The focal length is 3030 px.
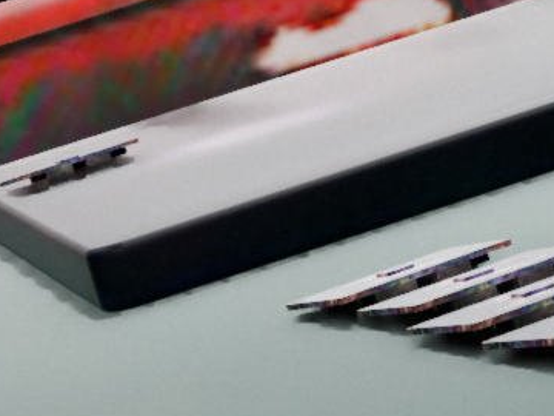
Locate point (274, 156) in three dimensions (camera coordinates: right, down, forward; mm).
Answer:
(-1, -14, 801)

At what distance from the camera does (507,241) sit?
60.0 centimetres

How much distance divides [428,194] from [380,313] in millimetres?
153

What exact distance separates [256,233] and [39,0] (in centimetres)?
37.2

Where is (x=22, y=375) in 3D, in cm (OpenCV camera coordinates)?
(-5.6, 3.6, 66.1)

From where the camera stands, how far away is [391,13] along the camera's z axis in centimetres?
112.2

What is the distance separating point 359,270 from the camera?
665 millimetres

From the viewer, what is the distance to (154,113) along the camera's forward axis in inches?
43.20

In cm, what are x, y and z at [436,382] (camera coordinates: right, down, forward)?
(2.7, 2.9, 50.6)

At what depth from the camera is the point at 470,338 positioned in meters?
0.538

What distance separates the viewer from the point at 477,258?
606mm

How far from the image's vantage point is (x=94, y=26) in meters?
1.086

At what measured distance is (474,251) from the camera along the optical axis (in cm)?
59.8

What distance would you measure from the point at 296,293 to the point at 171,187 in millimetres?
149

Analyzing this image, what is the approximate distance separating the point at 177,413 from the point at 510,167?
19.7cm

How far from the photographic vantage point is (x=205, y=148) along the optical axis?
34.75 inches

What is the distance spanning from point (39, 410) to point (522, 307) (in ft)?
0.418

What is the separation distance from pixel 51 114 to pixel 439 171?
38.1cm
